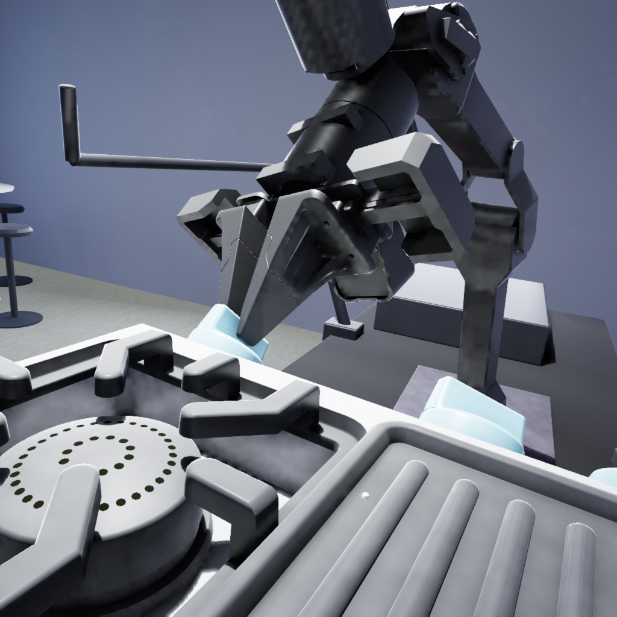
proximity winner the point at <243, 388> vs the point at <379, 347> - The point at <243, 388>.
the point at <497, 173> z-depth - 48.4 cm.
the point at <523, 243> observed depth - 51.1 cm.
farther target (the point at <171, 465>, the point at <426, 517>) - The point at <171, 465>.
